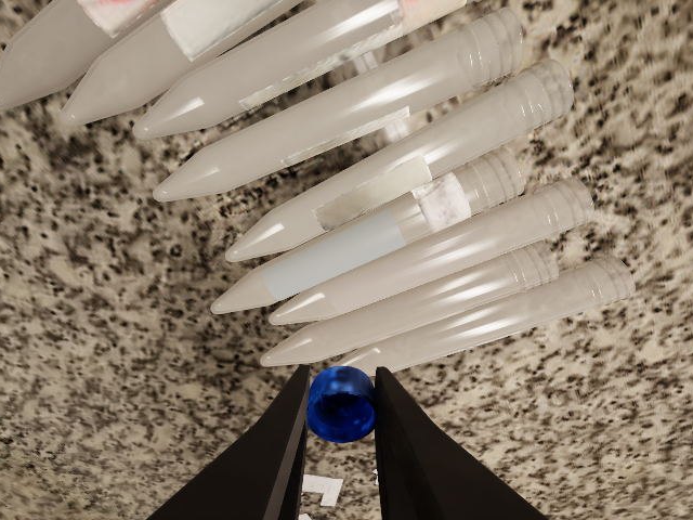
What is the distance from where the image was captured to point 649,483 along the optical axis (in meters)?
0.199

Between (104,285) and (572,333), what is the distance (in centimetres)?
19.7

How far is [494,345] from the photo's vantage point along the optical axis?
15.7cm

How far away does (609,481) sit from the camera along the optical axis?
7.81 inches

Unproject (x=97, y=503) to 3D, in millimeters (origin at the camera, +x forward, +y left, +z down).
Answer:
(206, 146, 142)

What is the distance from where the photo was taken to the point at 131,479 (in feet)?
0.644

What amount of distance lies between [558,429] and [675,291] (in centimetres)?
8.5

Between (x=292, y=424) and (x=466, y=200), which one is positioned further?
(x=466, y=200)

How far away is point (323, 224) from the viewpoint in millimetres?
116

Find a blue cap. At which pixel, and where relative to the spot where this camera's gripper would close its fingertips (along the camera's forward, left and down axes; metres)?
(330, 391), offset (-0.013, 0.003, -0.002)

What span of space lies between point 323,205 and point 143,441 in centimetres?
16.4

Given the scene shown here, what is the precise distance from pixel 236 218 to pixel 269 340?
5.7 centimetres

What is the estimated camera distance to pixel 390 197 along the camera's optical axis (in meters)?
0.113

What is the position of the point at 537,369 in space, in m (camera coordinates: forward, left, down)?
(0.163, -0.087, 0.050)

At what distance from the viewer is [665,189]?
12.7cm

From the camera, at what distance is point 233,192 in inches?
4.97

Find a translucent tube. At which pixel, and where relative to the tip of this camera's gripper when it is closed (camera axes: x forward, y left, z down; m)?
(109,94), offset (-0.009, 0.065, -0.083)

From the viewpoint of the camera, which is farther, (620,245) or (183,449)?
(183,449)

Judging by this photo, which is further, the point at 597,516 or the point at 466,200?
the point at 597,516
